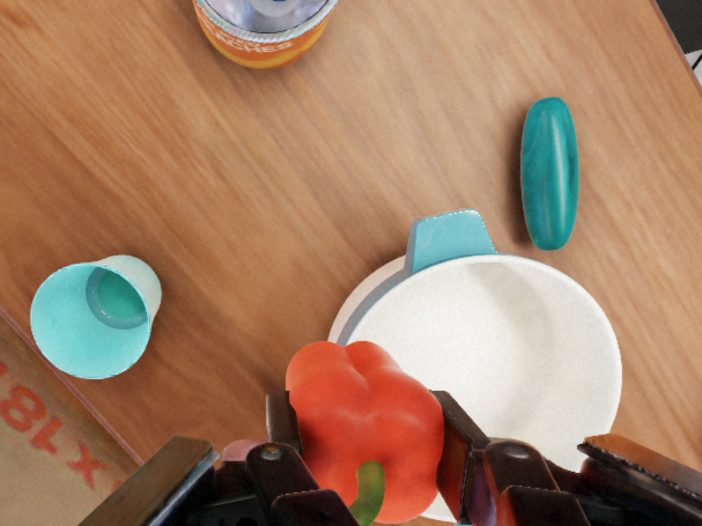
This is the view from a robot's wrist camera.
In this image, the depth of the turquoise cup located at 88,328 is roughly twenty-five centimetres.
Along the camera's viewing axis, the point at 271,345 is twenty-nine centimetres out.
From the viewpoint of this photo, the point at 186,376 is twenty-nine centimetres away.
